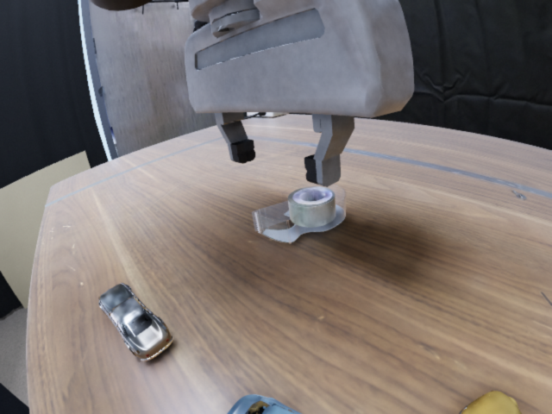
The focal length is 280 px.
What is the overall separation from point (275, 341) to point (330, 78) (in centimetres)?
13.7

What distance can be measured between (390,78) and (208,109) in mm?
162

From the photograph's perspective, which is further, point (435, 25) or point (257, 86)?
point (435, 25)

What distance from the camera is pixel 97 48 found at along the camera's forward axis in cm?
138.1

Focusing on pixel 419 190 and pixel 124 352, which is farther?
pixel 419 190

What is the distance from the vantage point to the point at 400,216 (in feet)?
0.776

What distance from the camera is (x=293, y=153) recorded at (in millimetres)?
454

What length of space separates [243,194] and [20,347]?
1.866 meters

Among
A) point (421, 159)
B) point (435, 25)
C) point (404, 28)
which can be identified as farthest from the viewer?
point (435, 25)

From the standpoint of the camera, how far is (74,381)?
0.114 metres

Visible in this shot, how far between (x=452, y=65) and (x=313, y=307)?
0.594 m

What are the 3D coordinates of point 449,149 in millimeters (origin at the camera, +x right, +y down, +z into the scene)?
(281, -93, 387)

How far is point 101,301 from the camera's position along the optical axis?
164mm

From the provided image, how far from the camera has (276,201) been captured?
29.8cm

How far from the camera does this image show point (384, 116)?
65.7cm

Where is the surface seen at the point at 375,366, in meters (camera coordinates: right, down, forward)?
(0.049, 0.078, 0.116)

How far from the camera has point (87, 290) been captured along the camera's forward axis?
194mm
